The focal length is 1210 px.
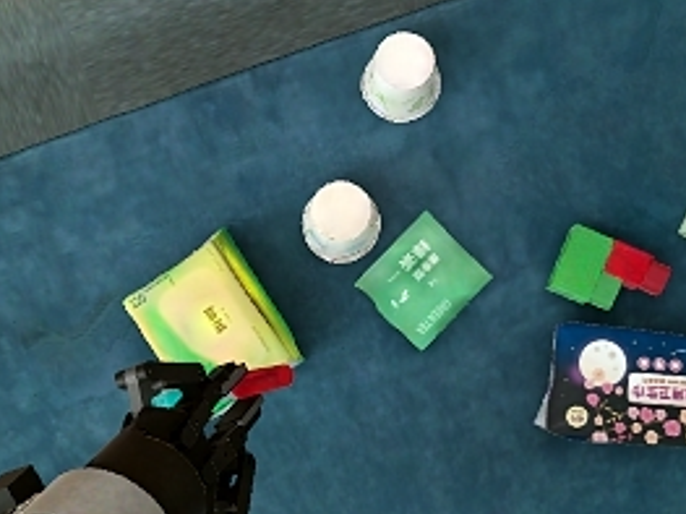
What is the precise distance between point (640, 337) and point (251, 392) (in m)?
0.41

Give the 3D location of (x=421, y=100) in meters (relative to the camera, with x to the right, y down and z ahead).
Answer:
(0.072, -0.144, 1.104)

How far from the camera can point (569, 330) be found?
1.07 m

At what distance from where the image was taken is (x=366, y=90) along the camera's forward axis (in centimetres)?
113.7

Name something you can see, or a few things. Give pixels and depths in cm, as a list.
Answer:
- dark blue sanitary pad pack (627, 403): 105.8 cm
- green tea bag packet (405, 293): 111.7 cm
- white paper cup (345, 230): 105.3 cm

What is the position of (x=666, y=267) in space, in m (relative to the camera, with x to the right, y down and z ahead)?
(0.296, 0.010, 1.098)

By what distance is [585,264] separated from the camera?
1.09 meters

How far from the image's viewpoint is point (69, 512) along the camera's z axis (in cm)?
63.1

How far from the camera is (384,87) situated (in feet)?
3.51

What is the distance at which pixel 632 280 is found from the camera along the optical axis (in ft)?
3.58

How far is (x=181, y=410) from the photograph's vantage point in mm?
753

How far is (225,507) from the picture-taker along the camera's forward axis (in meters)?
0.76

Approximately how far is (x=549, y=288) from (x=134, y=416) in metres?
0.50
